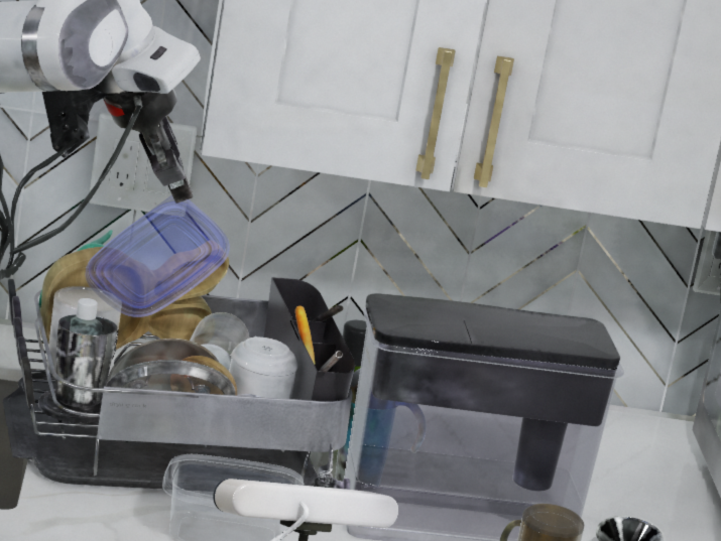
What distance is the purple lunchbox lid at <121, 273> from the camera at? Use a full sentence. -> The range from the camera to the purple lunchbox lid at <121, 273> is 2.67 m.
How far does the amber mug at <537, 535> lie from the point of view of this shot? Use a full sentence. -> The depth of the amber mug at <537, 535> is 2.53 m.
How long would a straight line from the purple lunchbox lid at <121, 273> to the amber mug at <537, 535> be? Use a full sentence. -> The direct distance between the purple lunchbox lid at <121, 273> and the amber mug at <537, 535> works out to 0.57 m.
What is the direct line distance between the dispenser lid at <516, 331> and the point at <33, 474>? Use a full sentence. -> A straight line from the dispenser lid at <516, 331> to the point at <33, 474> would be 0.58 m long.
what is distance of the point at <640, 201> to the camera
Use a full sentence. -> The z-distance from the camera to the point at <640, 201> is 2.70 m.
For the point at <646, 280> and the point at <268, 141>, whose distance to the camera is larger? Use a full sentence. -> Between the point at <646, 280> and the point at <268, 141>, the greater distance from the camera belongs to the point at <646, 280>.
